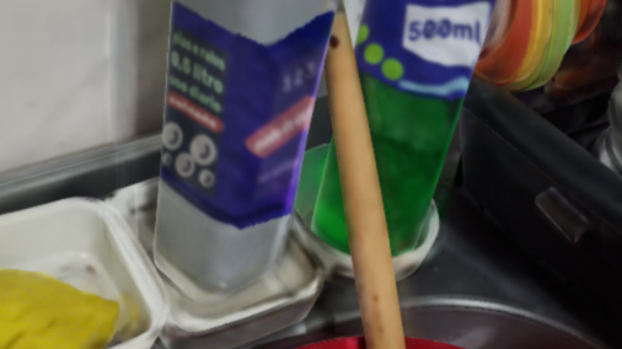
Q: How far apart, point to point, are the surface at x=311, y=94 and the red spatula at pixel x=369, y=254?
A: Approximately 8.0 centimeters.
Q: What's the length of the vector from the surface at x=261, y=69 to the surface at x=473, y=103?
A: Approximately 14.5 centimeters.
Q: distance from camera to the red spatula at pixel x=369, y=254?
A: Approximately 39.9 centimeters.
